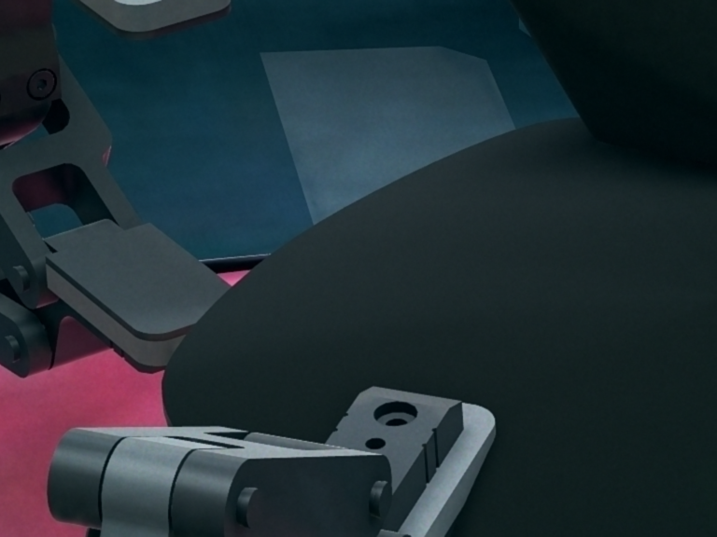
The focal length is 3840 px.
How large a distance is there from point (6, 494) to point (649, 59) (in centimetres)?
22.4

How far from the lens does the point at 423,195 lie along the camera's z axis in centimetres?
64.1

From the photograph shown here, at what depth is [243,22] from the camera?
939mm

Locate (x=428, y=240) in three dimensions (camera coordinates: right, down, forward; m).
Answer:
(0.011, -0.005, 0.622)

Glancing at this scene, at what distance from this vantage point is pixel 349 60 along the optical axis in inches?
36.30

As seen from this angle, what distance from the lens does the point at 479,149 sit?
657 millimetres

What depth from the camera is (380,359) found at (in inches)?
23.13

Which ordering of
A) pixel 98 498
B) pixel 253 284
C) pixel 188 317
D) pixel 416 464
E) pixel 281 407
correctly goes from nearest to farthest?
pixel 98 498, pixel 416 464, pixel 281 407, pixel 253 284, pixel 188 317

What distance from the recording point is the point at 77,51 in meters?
0.933

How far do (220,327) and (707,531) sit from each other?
98 millimetres

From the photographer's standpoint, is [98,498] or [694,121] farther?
[694,121]

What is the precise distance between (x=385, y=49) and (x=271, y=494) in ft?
1.478

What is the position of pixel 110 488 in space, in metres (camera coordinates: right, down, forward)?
(-0.031, 0.027, 0.474)

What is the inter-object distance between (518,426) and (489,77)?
35.1 centimetres

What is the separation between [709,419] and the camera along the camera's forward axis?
1.860ft

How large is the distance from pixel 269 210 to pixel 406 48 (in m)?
0.074

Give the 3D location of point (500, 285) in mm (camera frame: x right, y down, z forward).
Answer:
(22, 3, 601)

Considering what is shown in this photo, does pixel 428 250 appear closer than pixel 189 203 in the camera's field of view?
Yes

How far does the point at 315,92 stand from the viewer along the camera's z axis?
91.1 centimetres

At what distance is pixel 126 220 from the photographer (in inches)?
28.23

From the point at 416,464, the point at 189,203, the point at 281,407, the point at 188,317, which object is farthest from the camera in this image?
the point at 189,203

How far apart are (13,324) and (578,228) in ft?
0.484

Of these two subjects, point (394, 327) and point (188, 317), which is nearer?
point (394, 327)
